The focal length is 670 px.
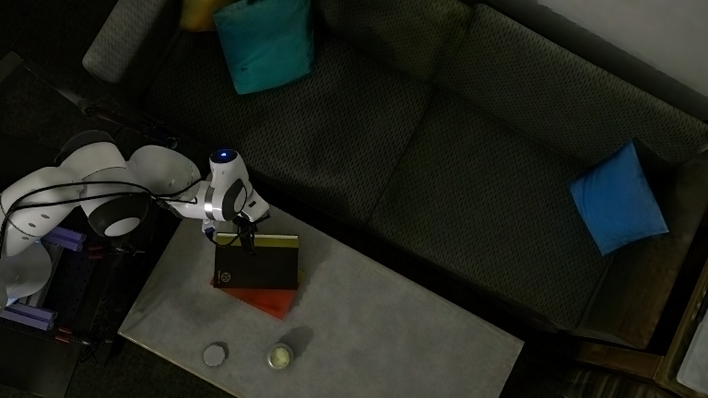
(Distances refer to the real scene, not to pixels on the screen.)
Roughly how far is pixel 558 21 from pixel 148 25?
1.205 meters

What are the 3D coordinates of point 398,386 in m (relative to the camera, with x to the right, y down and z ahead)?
(0.136, 0.572, 2.051)

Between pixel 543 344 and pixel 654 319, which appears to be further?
pixel 543 344

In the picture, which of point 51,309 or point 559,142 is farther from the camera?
point 559,142

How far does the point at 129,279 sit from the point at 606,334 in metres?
1.581

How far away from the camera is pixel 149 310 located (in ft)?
6.613

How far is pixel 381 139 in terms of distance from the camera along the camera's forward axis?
2.201m

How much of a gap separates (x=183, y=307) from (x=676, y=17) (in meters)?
1.583

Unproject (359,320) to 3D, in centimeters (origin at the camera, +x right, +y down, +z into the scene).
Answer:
(1.6, 37.2, 206.6)

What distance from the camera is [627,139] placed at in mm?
2032

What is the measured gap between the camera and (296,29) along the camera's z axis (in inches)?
79.30

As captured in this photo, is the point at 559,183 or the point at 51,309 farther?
the point at 559,183

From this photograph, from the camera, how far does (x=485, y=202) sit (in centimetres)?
221.4

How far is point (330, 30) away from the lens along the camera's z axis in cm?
217.6

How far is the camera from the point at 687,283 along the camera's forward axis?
103.67 inches

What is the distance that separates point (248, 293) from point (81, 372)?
83.7 cm

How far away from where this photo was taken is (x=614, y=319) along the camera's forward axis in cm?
198.7
